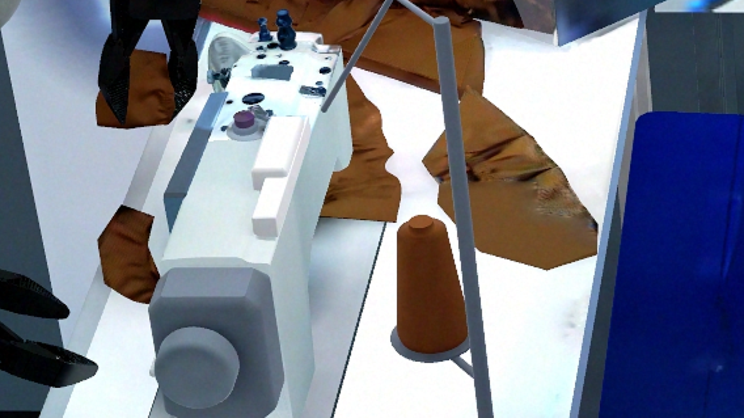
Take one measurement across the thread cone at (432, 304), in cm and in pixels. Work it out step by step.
Physical span ≈ 12.6 cm
Edge pixels: (432, 217), (432, 353)
Span in pixels = 353 - 217 = 136 px
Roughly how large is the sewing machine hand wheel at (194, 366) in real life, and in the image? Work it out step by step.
Physical span ≈ 7.6 cm
Edge pixels: (157, 354), (235, 380)
Span in pixels = sqrt((235 - 157)^2 + (380 - 354)^2) = 82 px
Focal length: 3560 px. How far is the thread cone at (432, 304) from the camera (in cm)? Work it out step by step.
Distance = focal length * physical span / span in pixels = 3560 * 12.6 / 136 = 329.8 cm
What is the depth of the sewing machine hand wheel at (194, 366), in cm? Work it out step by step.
Distance = focal length * physical span / span in pixels = 3560 * 7.6 / 82 = 330.0 cm
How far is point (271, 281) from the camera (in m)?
3.331
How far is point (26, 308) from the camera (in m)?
3.213
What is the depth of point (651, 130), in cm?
402.1
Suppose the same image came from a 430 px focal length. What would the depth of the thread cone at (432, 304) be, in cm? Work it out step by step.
Distance = focal length * physical span / span in pixels = 430 * 12.6 / 136 = 39.8 cm
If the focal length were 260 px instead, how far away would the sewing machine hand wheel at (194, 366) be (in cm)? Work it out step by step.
Distance = focal length * physical span / span in pixels = 260 * 7.6 / 82 = 24.1 cm
